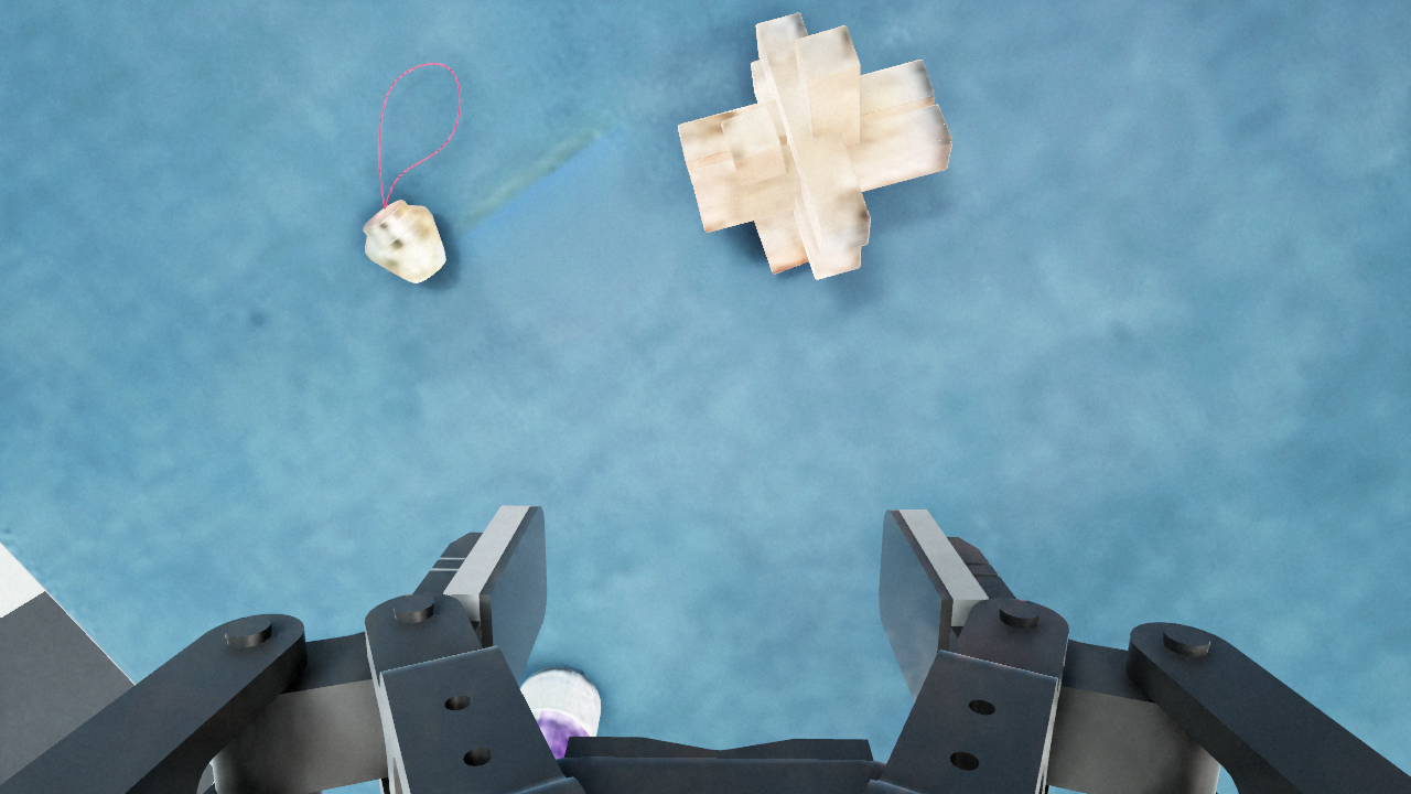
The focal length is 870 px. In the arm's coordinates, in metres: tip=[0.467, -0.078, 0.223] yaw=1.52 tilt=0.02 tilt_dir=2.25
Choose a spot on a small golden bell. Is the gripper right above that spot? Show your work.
Small golden bell: pixel (408, 250)
Where the gripper would land: (703, 383)
Offset right in the picture ≈ -0.092 m
Offset up in the picture ≈ 0.046 m
Picture right, in the arm's axes = (cos(yaw), sin(yaw)) = (cos(1.52), sin(1.52)) = (0.051, 0.999)
Picture up, in the arm's axes = (-sin(yaw), cos(yaw)) = (-0.999, 0.051)
Move = offset right × picture right + offset up × picture up = -0.092 × (0.051, 0.999) + 0.046 × (-0.999, 0.051) = (-0.051, -0.090) m
Goal = tip + move = (0.467, -0.078) + (-0.051, -0.090) = (0.416, -0.168) m
Distance to move = √((-0.051)² + (-0.090)²) = 0.103 m
Lined up (within 0.02 m)? 0.103 ≥ 0.02, so no
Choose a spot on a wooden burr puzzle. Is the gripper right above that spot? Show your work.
Wooden burr puzzle: pixel (811, 118)
Where the gripper would land: (703, 383)
Offset right in the picture ≈ 0.027 m
Offset up in the picture ≈ 0.084 m
Picture right, in the arm's axes = (cos(yaw), sin(yaw)) = (cos(1.52), sin(1.52)) = (0.051, 0.999)
Picture up, in the arm's axes = (-sin(yaw), cos(yaw)) = (-0.999, 0.051)
Move = offset right × picture right + offset up × picture up = 0.027 × (0.051, 0.999) + 0.084 × (-0.999, 0.051) = (-0.083, 0.031) m
Goal = tip + move = (0.467, -0.078) + (-0.083, 0.031) = (0.384, -0.047) m
Distance to move = √((-0.083)² + 0.031²) = 0.089 m
Lined up (within 0.02 m)? 0.089 ≥ 0.02, so no
